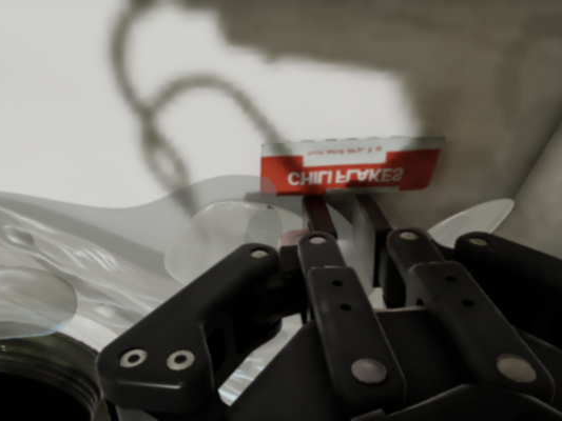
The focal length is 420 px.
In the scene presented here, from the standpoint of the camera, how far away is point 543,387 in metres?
0.07

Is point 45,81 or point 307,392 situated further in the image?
point 45,81

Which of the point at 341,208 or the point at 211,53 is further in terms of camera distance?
the point at 341,208

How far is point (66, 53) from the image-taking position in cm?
12.7

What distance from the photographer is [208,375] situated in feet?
0.27

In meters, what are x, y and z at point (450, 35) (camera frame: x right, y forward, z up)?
(0.052, 0.131, 0.053)

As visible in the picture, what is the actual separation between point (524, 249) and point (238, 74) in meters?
0.10

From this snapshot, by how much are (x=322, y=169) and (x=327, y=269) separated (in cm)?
6.2

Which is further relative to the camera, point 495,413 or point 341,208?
point 341,208

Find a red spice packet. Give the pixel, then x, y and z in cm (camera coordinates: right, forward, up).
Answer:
(386, 167), at (3.9, 15.8, 1.6)

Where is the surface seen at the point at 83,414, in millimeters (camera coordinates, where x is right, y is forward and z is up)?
(-124, 257, -128)

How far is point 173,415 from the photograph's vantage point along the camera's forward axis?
0.08 metres

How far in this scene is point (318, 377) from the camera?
8.1 cm

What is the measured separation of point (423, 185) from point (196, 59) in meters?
0.10

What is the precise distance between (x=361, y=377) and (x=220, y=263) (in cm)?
5.5

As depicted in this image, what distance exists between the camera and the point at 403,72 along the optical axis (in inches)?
5.42

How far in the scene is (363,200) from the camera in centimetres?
16.0

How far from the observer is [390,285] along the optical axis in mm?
132
